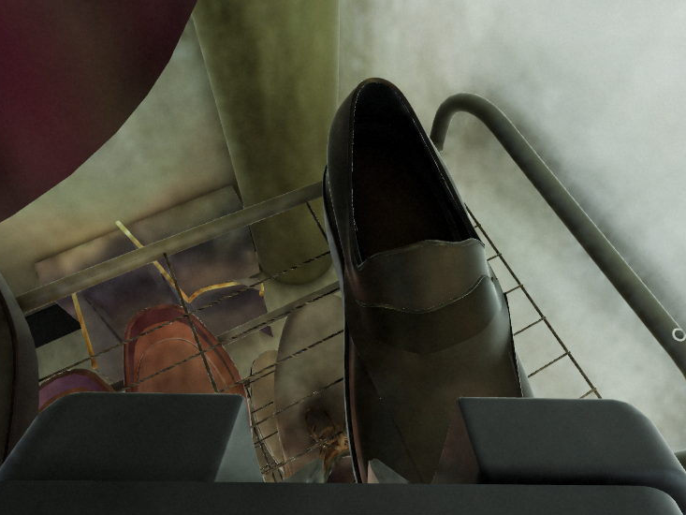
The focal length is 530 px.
- farther one between the spot at pixel (386, 184) and the shoe rack near (685, 350): the spot at pixel (386, 184)
- distance camera to the spot at pixel (57, 32): 3.8 cm
- the spot at pixel (370, 162) vs the spot at pixel (653, 308) depth delta: 10.0 cm
- the spot at pixel (632, 139) range from camera: 27.5 cm
- the spot at pixel (84, 332) z-depth: 67.0 cm
- the spot at pixel (211, 510) z distance from camera: 4.2 cm
